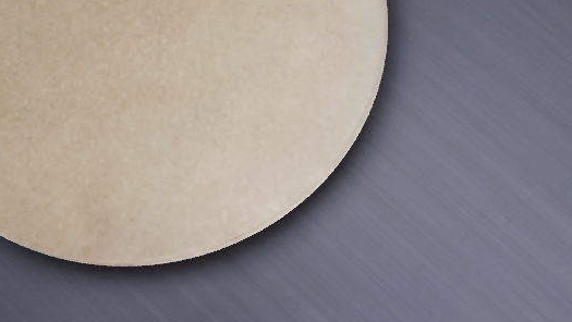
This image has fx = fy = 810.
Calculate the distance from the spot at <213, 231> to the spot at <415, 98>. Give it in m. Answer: Roughly 0.090 m in a straight line.
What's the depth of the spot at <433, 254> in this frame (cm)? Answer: The spot at <433, 254> sits about 28.3 cm away.
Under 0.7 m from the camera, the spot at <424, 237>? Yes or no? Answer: yes
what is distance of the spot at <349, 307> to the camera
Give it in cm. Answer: Depth: 27.8 cm.
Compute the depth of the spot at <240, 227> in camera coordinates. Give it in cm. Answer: I'd say 27.5 cm.
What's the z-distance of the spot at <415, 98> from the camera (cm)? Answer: Depth: 30.0 cm.
